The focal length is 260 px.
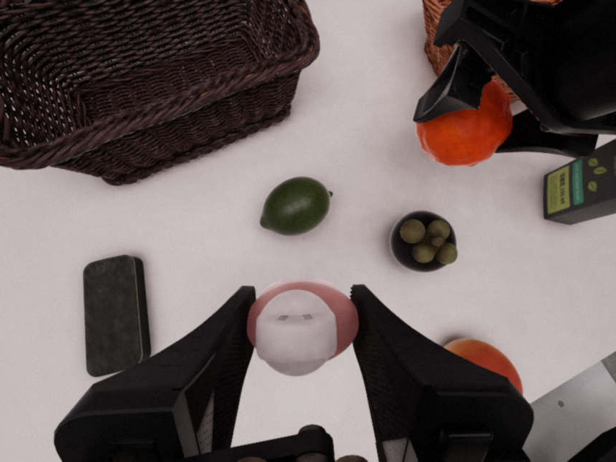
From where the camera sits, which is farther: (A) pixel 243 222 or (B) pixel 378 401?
(A) pixel 243 222

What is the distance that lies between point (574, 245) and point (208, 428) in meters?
0.414

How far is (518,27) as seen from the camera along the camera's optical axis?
0.135 m

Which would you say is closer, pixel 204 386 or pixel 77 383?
pixel 204 386

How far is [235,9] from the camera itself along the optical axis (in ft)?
1.060

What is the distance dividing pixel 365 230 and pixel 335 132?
134 mm

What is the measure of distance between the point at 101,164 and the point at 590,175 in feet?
1.623

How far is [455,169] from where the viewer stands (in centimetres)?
32.1

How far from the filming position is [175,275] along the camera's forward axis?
0.917 ft

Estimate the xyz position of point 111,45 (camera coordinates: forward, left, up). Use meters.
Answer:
(0.300, 0.229, 0.217)

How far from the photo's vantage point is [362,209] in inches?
11.99

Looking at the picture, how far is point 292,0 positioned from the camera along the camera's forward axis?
246mm

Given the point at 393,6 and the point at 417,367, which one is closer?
the point at 417,367

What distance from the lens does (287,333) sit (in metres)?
0.076

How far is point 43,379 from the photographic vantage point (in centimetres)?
25.2

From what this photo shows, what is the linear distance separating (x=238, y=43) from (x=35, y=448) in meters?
0.494

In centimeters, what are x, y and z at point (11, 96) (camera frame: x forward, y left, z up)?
(24.2, 27.8, 12.6)
